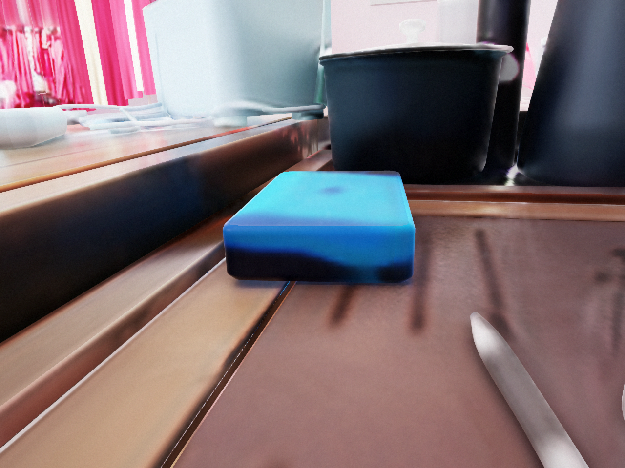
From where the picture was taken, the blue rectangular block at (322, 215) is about 18.3 centimetres away.
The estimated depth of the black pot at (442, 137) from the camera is 35.9 centimetres.
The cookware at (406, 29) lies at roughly 39.2 centimetres from the camera.
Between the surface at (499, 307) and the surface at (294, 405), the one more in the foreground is the surface at (294, 405).
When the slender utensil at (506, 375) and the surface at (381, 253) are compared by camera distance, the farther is the surface at (381, 253).
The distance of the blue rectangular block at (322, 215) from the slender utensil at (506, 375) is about 9.7 centimetres.
